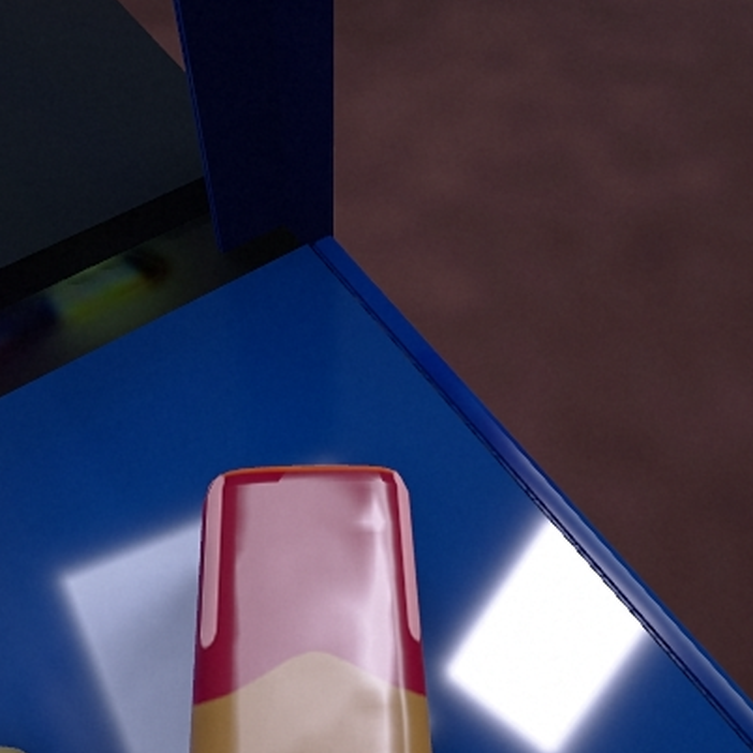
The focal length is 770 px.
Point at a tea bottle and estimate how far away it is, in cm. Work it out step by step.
Position in the image: (280, 684)
Opposite edges: (191, 715), (428, 715)
Apparent span = 428 − 191 = 237 px
Physical span ≈ 5.1 cm
Depth = focal length × physical span / apparent span = 770 × 5.1 / 237 = 16.6 cm
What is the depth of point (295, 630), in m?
0.170
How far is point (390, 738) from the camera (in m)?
0.160
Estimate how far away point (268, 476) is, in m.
0.188
